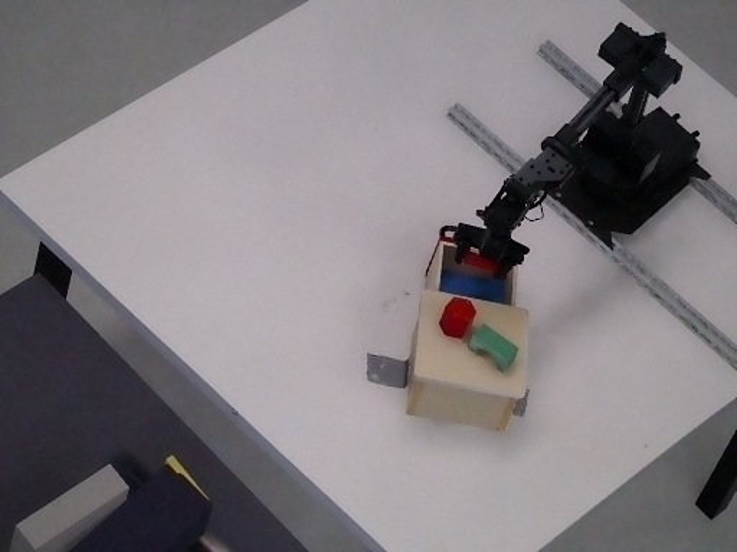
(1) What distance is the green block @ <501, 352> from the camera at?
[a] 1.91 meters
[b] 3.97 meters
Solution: b
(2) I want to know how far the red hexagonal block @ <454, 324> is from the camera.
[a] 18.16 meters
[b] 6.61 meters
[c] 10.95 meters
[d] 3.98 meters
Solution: d
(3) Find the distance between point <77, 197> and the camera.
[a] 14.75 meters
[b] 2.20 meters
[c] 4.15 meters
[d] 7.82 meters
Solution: c
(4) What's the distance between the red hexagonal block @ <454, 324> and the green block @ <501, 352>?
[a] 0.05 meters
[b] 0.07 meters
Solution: b
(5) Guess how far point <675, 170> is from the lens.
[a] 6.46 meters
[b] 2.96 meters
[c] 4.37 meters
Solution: c
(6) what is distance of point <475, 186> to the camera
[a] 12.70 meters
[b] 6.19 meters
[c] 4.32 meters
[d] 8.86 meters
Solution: c
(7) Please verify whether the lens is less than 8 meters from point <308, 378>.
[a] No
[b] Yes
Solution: b
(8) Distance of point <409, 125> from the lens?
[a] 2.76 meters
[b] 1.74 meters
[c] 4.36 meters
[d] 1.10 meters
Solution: c
